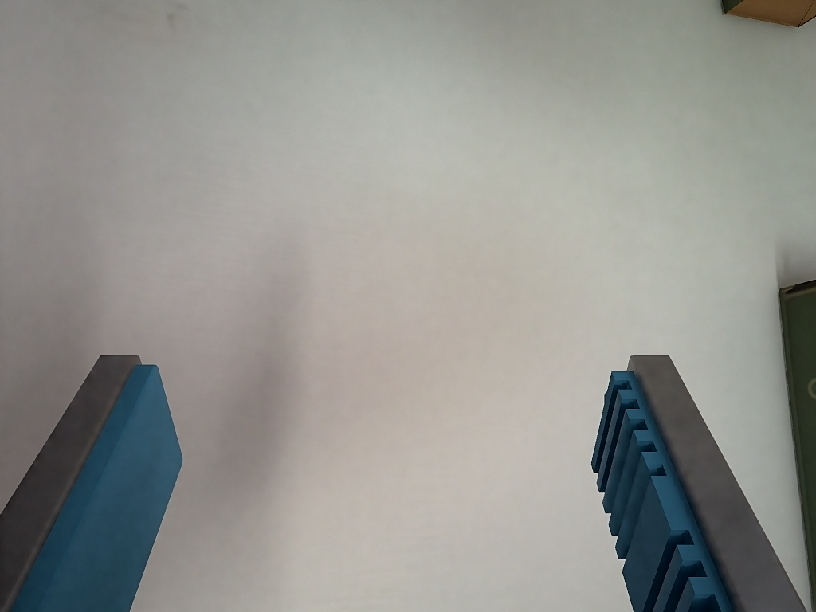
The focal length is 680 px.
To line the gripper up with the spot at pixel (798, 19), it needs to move 25 cm to the right.
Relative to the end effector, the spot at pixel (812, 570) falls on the right.
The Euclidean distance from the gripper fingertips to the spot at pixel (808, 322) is 33 cm.
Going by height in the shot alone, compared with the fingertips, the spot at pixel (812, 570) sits lower.
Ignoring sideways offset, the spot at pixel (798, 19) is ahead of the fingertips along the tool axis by 37 cm.
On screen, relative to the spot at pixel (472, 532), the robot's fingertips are higher.
